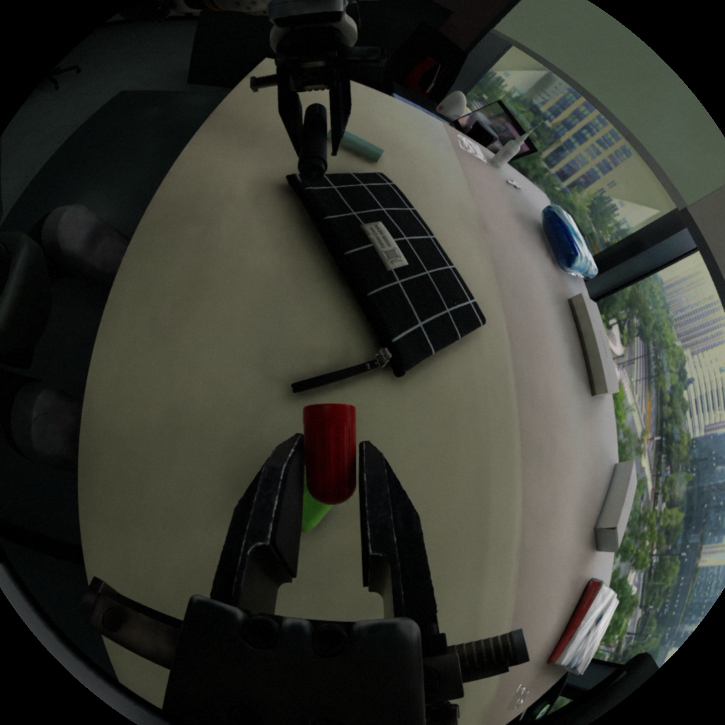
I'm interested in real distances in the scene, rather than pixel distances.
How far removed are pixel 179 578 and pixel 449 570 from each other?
21.3cm

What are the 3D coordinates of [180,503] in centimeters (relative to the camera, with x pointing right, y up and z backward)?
(-11.3, -8.7, -14.3)

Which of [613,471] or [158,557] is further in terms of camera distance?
[613,471]

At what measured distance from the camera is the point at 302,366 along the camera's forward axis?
20.5 centimetres

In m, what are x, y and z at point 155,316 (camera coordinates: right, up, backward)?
(-0.143, 0.031, -0.166)

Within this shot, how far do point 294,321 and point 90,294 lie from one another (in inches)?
43.01

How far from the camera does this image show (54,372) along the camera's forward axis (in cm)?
60.7

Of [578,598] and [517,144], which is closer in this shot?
[578,598]

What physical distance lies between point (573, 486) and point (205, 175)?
583 millimetres

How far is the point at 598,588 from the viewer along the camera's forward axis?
265 mm

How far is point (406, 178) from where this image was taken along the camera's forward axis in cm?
33.3

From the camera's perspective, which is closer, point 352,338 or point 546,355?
point 352,338

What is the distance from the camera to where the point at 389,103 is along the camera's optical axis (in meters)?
0.416

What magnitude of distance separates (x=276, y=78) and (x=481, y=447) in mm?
369

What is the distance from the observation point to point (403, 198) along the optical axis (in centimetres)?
28.5

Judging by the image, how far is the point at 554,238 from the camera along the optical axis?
46.8 centimetres

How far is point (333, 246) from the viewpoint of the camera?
0.229 m
